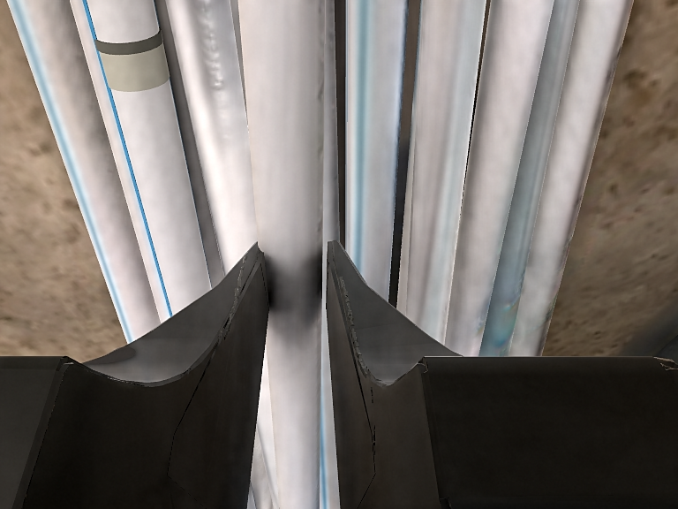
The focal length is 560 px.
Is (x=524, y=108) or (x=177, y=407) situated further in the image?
(x=524, y=108)

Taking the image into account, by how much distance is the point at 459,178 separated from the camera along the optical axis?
0.173 m

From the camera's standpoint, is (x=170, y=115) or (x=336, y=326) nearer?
(x=336, y=326)

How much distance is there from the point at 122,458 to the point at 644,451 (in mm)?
41

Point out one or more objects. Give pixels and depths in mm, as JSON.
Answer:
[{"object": "long white pipe", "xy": [176, 252], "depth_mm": 185}, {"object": "stacked pipe", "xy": [384, 73], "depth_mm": 150}]

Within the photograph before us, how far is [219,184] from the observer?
17.5 cm

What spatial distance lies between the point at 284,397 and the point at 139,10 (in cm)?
11.4

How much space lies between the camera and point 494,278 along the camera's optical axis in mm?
217

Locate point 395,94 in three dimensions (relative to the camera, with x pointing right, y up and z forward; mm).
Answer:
(16, 45, 155)

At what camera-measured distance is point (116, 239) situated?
0.656 feet

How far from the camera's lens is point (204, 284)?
20.1 centimetres

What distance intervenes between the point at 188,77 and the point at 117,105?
0.021 metres

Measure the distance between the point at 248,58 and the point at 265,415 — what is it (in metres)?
0.190

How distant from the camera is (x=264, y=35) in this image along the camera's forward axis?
10.2cm

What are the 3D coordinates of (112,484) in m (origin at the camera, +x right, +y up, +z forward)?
(-0.019, -0.019, 0.046)

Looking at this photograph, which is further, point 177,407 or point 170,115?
point 170,115

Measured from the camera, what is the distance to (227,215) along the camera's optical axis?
18.3 centimetres

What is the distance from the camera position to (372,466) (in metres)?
0.063
